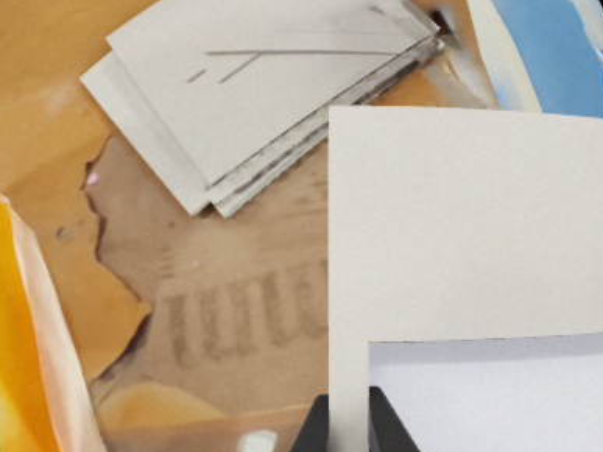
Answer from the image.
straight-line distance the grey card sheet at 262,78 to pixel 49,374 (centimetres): 18.9
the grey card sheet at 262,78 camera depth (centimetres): 25.5
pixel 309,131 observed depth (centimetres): 25.0
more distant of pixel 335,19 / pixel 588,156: pixel 335,19
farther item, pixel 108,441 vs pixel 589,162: pixel 108,441
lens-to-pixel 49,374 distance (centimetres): 22.9
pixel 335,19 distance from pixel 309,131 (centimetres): 6.9
